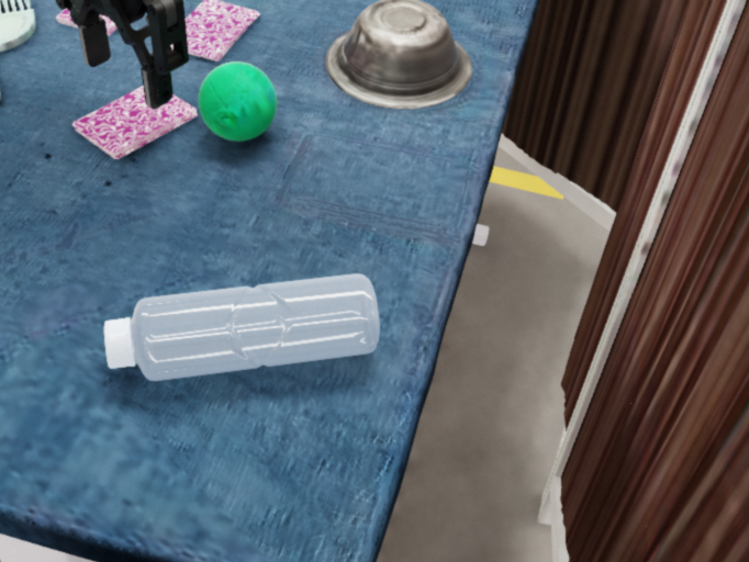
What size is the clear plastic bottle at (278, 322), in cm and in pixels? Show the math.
Physical span ≈ 15.8 cm
Edges: (131, 341), (377, 311)
Span in pixels = √((377 - 131)² + (341 - 311)²) = 248 px
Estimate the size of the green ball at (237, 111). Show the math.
Physical span ≈ 6.4 cm
Edges: (237, 61), (237, 141)
Span in pixels = 141 - 61 = 80 px
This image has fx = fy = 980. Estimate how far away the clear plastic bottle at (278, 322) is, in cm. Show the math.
Distance from the camera = focal length × physical span / span in pixels = 980 × 15.8 / 248 = 62.4 cm
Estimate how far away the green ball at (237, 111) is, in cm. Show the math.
Distance from the camera = focal length × physical span / span in pixels = 980 × 6.4 / 80 = 78.4 cm
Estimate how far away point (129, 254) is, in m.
0.730
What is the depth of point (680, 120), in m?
0.969
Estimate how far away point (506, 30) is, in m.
0.955
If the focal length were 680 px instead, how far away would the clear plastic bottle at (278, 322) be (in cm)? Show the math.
Distance from the camera = focal length × physical span / span in pixels = 680 × 15.8 / 248 = 43.3 cm
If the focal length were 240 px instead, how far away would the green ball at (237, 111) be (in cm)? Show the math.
Distance from the camera = focal length × physical span / span in pixels = 240 × 6.4 / 80 = 19.2 cm
